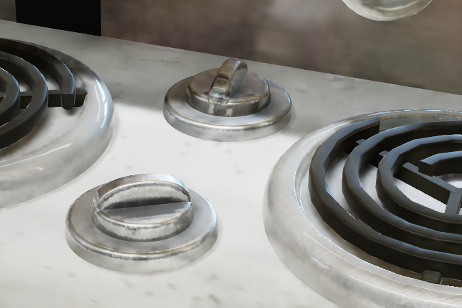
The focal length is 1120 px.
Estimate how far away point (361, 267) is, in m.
0.35
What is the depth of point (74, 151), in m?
0.42
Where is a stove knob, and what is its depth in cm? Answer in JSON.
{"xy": [116, 215], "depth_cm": 37.6}
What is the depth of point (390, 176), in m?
0.39
